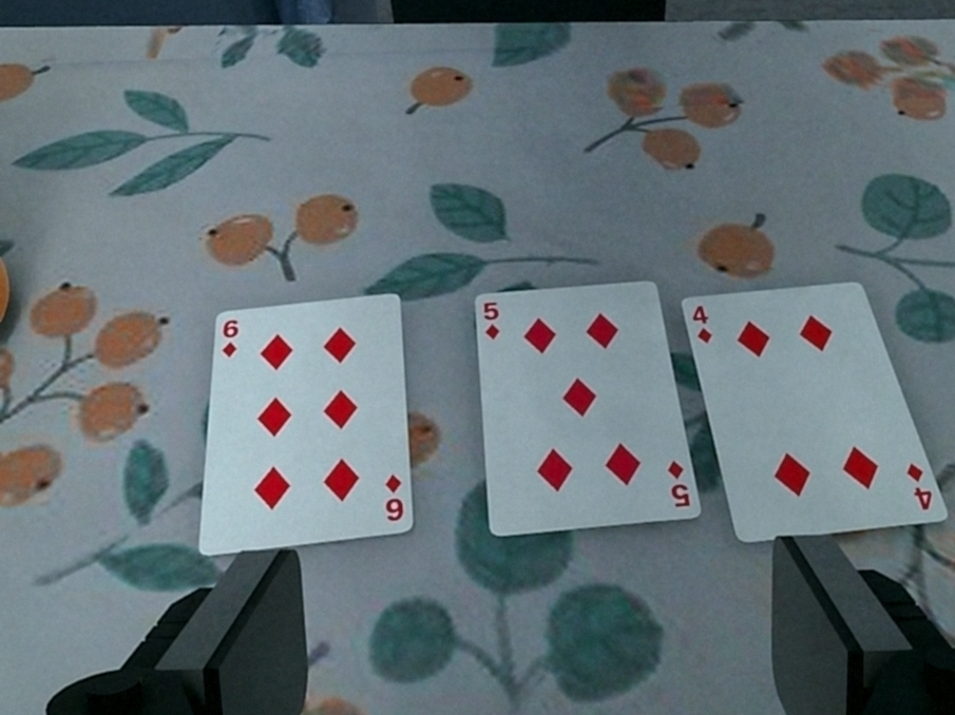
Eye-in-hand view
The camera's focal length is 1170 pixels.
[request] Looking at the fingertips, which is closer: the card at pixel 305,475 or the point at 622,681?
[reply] The point at 622,681
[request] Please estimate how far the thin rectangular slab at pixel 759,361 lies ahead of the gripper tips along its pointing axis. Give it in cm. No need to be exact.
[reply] 19 cm
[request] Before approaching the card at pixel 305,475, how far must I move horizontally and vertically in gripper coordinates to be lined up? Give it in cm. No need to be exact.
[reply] Left 7 cm; down 3 cm
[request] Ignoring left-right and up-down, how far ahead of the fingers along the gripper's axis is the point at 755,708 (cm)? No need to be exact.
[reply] 12 cm
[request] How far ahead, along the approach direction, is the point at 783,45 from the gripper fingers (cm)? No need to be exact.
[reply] 32 cm
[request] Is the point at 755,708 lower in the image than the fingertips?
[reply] Yes
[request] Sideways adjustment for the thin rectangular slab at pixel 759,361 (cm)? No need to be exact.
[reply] Right 6 cm
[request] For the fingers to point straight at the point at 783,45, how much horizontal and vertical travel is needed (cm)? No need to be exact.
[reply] Right 9 cm; up 9 cm
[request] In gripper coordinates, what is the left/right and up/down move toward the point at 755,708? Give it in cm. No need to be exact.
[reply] Right 5 cm; down 8 cm
